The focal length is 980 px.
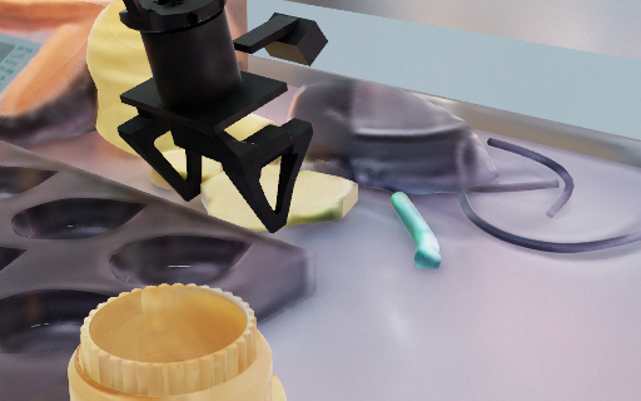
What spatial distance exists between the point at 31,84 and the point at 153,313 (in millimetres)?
512

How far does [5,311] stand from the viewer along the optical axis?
54.4cm

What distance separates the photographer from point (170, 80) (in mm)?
631

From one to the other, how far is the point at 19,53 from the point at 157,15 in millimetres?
361

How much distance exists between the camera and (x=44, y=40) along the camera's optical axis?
2.989ft

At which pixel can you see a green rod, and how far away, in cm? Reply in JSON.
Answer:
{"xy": [423, 234], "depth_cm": 66.7}

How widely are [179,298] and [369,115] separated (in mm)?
431

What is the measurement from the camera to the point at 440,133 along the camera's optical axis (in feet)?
2.670

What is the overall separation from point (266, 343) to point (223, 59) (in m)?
0.280

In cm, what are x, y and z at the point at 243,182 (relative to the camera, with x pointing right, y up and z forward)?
(-4.9, 1.2, 62.6)

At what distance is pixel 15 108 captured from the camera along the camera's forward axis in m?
0.858

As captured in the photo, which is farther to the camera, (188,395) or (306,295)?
(306,295)

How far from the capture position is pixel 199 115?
0.629m

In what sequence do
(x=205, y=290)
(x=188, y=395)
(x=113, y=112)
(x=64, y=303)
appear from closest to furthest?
(x=188, y=395), (x=205, y=290), (x=64, y=303), (x=113, y=112)

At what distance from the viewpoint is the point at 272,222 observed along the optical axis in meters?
0.676

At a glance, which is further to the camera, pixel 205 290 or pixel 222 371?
pixel 205 290

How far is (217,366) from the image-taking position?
1.204 feet

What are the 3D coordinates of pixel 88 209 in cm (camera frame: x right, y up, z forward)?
(-16.2, -0.7, 68.2)
